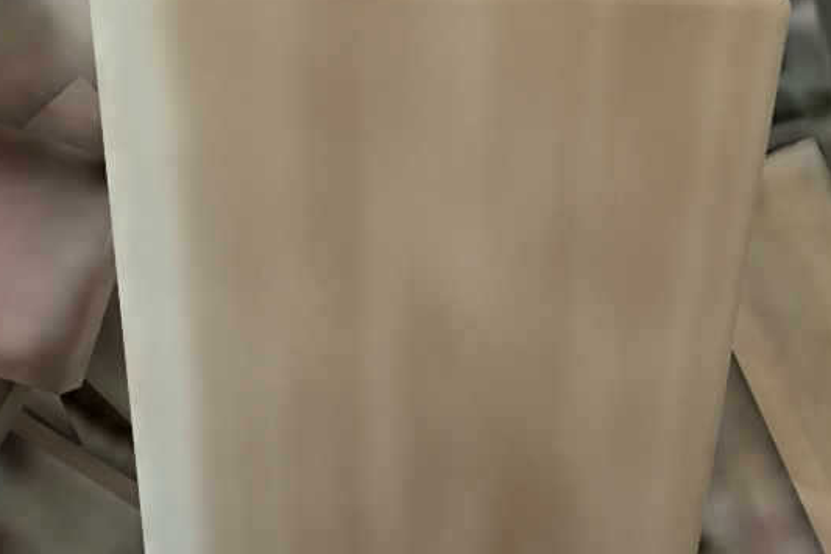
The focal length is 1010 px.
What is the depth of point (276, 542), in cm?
8.7
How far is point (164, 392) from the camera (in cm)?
8.1
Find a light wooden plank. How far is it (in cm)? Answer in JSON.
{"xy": [504, 415], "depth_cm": 8.1}
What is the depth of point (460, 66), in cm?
7.0
